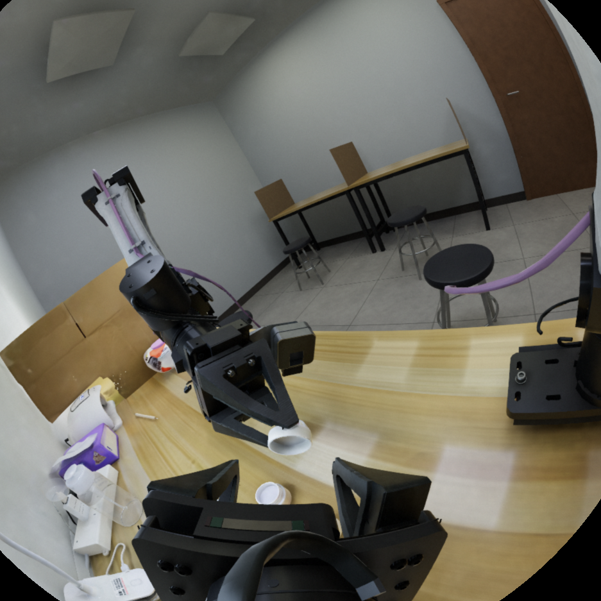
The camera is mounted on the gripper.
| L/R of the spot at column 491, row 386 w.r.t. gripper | right |
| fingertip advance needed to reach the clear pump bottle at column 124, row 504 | 11 centimetres |
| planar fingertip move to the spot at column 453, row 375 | 20 centimetres to the right / 2 centimetres up |
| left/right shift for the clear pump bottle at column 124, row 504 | 22 centimetres to the left |
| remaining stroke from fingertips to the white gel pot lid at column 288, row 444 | 5 centimetres |
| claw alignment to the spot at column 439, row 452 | 15 centimetres to the right / 4 centimetres down |
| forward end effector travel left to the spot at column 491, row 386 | 7 centimetres |
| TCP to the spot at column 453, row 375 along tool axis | 11 centimetres |
